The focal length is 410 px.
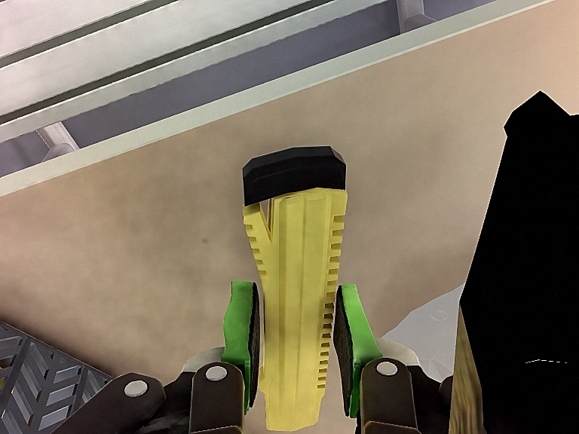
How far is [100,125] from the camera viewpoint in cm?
104.6

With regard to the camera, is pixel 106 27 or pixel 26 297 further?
pixel 106 27

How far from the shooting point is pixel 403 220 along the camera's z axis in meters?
0.202

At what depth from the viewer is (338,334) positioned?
14.1 centimetres

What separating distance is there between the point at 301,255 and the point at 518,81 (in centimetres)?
11.8

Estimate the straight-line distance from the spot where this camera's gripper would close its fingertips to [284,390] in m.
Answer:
0.038

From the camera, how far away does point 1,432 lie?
0.167 meters

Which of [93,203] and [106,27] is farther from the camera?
[106,27]

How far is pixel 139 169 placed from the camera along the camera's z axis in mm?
165

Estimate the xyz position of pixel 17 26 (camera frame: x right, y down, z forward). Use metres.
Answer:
(-0.157, -0.110, 0.238)

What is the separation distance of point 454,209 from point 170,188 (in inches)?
5.28

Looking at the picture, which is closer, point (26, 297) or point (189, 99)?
point (26, 297)

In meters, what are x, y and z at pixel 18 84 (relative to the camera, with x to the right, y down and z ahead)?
(-0.168, -0.082, 0.256)

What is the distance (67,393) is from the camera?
0.238 metres

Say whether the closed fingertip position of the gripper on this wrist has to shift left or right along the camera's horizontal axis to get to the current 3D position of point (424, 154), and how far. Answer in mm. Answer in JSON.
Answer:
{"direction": "right", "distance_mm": 57}

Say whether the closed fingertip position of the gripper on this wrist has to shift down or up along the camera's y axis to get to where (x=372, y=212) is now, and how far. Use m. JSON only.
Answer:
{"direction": "up", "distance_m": 0.038}

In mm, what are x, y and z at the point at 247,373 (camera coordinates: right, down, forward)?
(-12, 44, 116)

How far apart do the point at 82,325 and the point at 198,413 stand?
14.3cm

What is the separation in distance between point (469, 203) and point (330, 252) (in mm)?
104

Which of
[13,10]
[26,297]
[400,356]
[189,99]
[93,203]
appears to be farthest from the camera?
[189,99]

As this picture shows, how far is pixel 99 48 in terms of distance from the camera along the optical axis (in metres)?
0.251

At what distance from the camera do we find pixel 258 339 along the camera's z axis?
137 mm

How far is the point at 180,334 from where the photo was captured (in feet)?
0.743

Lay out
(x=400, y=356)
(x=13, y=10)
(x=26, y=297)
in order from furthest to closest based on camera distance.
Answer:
(x=13, y=10) → (x=26, y=297) → (x=400, y=356)

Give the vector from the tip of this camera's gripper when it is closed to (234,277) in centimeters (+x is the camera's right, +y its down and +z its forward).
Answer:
(-3.1, -0.6, 5.4)

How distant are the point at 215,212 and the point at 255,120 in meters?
0.046

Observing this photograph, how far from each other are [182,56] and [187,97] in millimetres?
818
